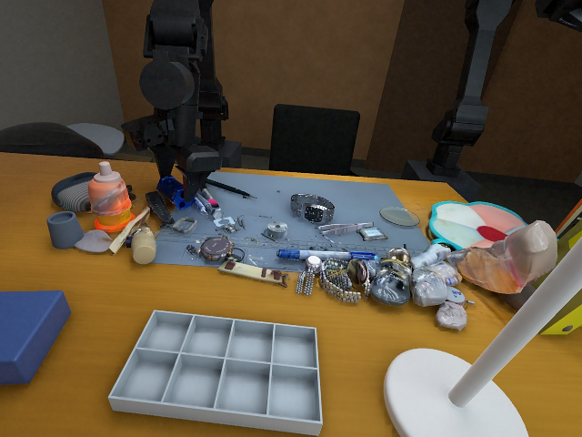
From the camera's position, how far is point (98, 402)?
0.784 feet

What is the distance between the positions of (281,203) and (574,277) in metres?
0.44

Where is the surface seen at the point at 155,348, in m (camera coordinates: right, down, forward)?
(-0.133, 0.127, 0.284)

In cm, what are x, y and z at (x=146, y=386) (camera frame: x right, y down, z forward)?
(-12.7, 14.7, 25.2)

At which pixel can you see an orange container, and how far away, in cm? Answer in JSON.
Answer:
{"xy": [113, 218], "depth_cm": 43.3}

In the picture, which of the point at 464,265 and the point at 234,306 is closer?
the point at 234,306

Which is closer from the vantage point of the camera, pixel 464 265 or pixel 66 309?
pixel 66 309

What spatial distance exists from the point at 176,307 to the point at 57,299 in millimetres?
117

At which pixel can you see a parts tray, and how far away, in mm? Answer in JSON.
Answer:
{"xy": [195, 371], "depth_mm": 269}

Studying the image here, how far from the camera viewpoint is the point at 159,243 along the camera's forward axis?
16.83 inches

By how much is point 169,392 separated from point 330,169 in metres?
1.46

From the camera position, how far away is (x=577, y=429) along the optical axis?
10.89 inches

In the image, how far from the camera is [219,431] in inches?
9.23

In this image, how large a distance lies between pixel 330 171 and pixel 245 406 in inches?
56.90

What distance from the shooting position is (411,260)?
431 millimetres

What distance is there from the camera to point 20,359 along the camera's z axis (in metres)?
0.23

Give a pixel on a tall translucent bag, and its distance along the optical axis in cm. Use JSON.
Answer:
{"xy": [528, 244], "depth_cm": 33.6}

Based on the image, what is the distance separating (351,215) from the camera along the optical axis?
1.837 feet

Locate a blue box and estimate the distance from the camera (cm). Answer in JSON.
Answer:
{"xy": [14, 340], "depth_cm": 23.8}

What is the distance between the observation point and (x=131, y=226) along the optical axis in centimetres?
43.7

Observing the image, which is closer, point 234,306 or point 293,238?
point 234,306

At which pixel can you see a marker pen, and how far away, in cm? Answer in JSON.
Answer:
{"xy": [293, 252], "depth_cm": 41.6}
